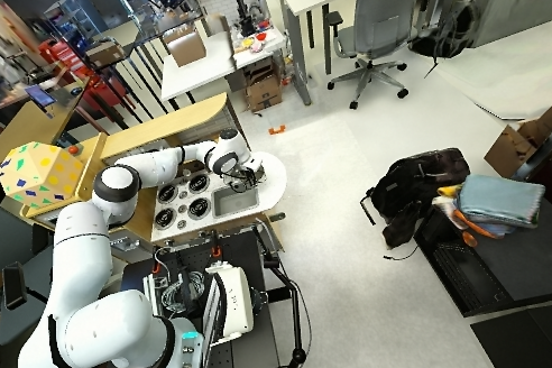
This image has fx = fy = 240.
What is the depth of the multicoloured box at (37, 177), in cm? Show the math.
Physical size ≈ 24.6 cm
Opposite edges: (24, 203), (53, 146)
Size in pixels = √((53 − 24)² + (203 − 146)²) = 64 px
Distance = focal length × physical size / size in pixels = 240 × 24.6 / 64 = 92.2 cm
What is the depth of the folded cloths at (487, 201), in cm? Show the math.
Physical size ≈ 23.1 cm
Opposite edges: (481, 234), (492, 176)
Size in pixels = √((492 − 481)² + (234 − 176)²) = 59 px
Distance = focal length × physical size / size in pixels = 240 × 23.1 / 59 = 94.0 cm
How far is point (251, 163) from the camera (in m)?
0.97
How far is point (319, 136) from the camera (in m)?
2.06
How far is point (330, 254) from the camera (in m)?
1.48
